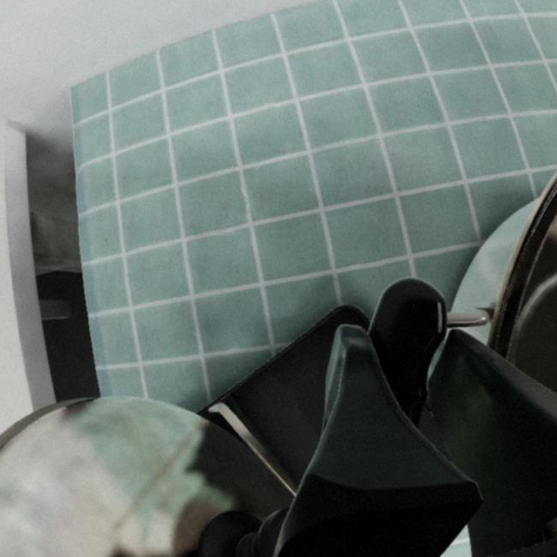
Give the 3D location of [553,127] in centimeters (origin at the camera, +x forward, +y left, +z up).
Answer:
(23.8, -19.1, 10.1)

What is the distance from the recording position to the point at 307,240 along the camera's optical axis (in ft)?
0.87

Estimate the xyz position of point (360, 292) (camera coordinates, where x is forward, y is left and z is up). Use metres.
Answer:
(0.259, -0.051, -0.009)

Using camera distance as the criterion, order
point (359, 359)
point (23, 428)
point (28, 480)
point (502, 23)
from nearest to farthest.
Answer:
point (359, 359) < point (28, 480) < point (23, 428) < point (502, 23)

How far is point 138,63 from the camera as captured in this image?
11.67 inches

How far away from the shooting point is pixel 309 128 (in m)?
0.27

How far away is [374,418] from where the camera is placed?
0.225ft

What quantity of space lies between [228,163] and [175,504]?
0.21 m

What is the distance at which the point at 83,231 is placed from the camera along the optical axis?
29.8 cm

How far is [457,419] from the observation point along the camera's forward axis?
0.10 meters

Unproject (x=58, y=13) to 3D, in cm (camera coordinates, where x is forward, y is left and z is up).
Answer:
(22.5, 14.7, 18.5)

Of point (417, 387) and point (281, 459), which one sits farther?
point (281, 459)

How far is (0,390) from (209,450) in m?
0.25

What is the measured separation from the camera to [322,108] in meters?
0.27

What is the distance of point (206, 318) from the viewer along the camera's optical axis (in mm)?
276

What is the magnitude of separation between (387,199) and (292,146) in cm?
7.1

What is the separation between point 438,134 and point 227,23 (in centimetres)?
17.9

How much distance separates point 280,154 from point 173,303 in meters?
0.12

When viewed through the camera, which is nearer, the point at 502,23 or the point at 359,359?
the point at 359,359

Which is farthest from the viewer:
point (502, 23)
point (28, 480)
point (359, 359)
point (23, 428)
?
point (502, 23)

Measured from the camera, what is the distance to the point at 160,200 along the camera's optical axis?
0.29 m

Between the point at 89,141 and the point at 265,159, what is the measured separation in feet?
0.48
